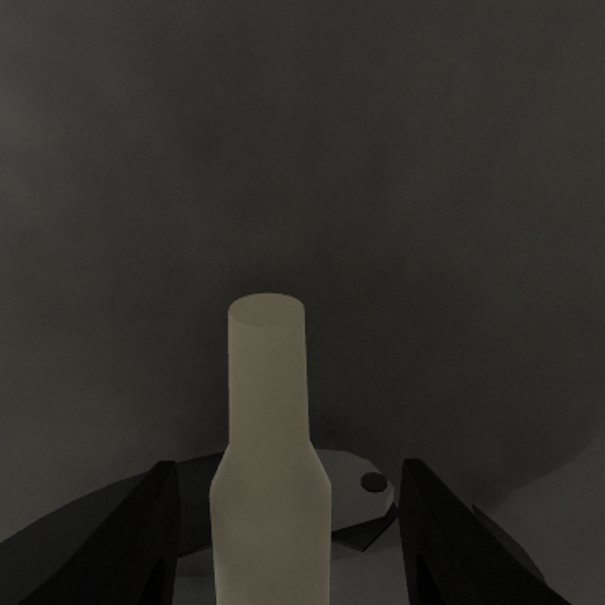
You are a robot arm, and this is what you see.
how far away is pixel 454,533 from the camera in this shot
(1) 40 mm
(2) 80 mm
2

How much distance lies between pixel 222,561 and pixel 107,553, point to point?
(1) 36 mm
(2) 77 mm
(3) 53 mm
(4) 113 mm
1

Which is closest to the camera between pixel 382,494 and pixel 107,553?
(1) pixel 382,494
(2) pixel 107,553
2

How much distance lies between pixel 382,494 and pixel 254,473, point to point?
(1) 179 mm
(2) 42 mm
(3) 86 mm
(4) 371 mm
2

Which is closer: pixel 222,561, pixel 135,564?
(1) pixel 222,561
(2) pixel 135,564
2

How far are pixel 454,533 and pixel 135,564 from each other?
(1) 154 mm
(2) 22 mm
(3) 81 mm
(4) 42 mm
4

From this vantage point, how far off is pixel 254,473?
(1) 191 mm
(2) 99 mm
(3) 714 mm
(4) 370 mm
2

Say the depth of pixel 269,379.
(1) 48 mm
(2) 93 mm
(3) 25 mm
2

